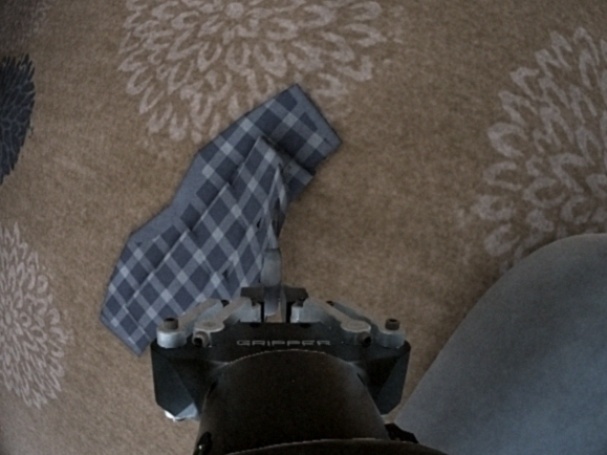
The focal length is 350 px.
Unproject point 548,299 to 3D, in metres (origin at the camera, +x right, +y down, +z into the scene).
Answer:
(0.178, 0.053, 0.210)

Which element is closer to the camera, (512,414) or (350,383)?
(350,383)

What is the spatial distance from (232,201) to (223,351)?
1.032 feet

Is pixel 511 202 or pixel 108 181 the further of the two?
pixel 108 181

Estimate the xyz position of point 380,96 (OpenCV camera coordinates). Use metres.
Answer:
(0.094, -0.154, 0.397)

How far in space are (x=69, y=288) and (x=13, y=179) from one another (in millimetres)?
272

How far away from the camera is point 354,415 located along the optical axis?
0.064 metres

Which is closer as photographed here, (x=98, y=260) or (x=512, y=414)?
(x=512, y=414)

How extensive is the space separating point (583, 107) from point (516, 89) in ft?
0.346

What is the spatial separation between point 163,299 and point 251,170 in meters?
0.217

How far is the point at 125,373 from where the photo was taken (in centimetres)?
48.7

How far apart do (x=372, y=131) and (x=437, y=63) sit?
0.404 feet

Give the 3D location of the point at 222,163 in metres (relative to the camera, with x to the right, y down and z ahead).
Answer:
(-0.102, -0.082, 0.434)

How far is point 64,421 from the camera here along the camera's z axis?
53.2 cm

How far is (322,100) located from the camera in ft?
1.349

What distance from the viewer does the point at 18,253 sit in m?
0.533

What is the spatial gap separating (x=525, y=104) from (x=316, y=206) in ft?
0.973

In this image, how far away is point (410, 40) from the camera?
386mm

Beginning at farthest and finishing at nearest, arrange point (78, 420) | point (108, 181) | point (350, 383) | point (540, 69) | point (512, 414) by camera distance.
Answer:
point (78, 420) → point (108, 181) → point (540, 69) → point (512, 414) → point (350, 383)

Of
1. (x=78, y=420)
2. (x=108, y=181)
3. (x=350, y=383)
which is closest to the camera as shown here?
(x=350, y=383)

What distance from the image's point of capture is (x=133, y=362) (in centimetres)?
48.2

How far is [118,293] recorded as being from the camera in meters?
0.475

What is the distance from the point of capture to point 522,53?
357mm
